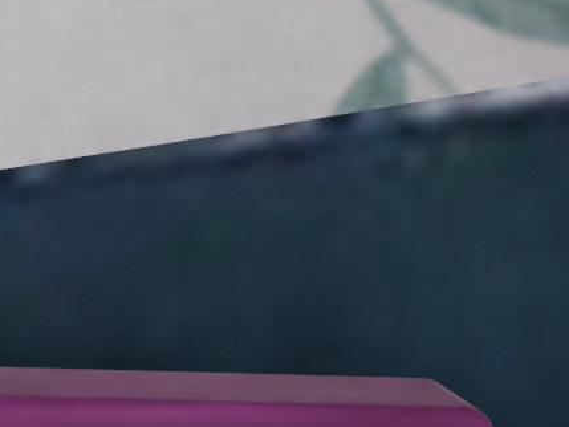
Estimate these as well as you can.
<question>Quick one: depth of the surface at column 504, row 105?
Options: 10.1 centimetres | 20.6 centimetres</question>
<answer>20.6 centimetres</answer>
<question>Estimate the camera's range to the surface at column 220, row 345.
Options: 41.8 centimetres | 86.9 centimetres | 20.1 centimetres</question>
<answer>20.1 centimetres</answer>
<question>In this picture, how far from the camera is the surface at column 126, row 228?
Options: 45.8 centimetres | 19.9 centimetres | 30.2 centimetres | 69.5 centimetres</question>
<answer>19.9 centimetres</answer>
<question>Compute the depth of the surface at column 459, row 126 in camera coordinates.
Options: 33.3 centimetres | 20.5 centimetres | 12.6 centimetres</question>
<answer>20.5 centimetres</answer>
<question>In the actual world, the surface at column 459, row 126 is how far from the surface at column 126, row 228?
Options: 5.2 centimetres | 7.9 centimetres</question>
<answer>5.2 centimetres</answer>
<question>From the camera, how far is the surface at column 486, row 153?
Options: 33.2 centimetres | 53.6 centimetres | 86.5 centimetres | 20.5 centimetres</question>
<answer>20.5 centimetres</answer>
